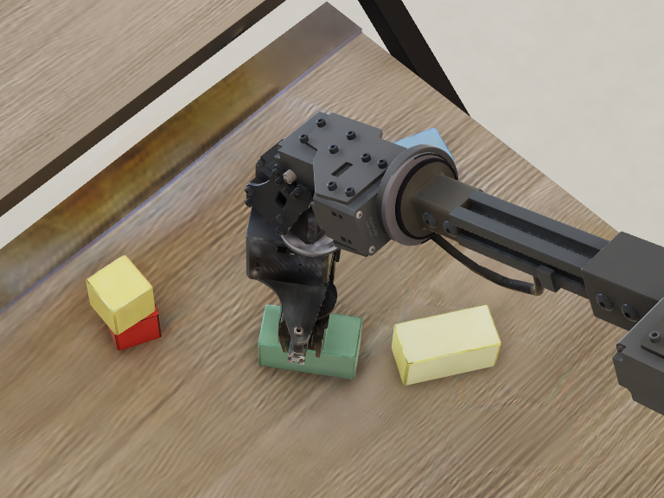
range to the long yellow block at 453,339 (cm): 103.7
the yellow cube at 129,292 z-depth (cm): 101.2
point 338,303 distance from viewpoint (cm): 108.1
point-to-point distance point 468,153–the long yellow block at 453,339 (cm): 16.3
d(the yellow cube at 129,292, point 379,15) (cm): 28.8
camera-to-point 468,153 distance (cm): 114.6
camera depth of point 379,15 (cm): 116.9
